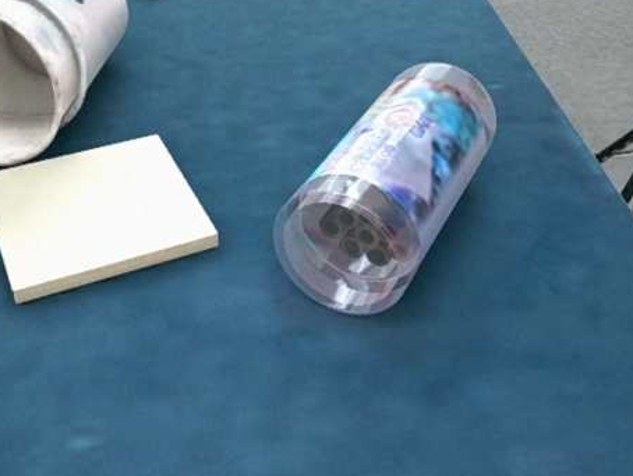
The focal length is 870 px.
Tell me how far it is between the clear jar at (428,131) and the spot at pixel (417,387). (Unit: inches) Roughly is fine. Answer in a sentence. Taking depth into account, the clear jar at (428,131) and the spot at pixel (417,387) are 4 in apart.
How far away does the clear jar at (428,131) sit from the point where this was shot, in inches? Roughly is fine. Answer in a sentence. From the lens, the clear jar at (428,131) is about 13 in away.
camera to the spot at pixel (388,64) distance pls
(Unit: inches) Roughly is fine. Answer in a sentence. The scene depth at the spot at pixel (388,64) is 18 in.
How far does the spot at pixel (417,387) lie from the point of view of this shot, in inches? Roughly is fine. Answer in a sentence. From the viewpoint of this photo, the spot at pixel (417,387) is 12 in away.
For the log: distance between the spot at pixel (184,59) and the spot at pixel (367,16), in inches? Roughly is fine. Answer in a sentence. A straight line from the spot at pixel (184,59) to the spot at pixel (367,16) would be 5 in long.
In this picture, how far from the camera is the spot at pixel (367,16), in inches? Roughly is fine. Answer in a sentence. The spot at pixel (367,16) sits 20 in from the camera.
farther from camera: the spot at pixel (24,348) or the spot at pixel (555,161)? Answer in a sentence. Measured from the camera, the farther of the spot at pixel (24,348) and the spot at pixel (555,161) is the spot at pixel (555,161).
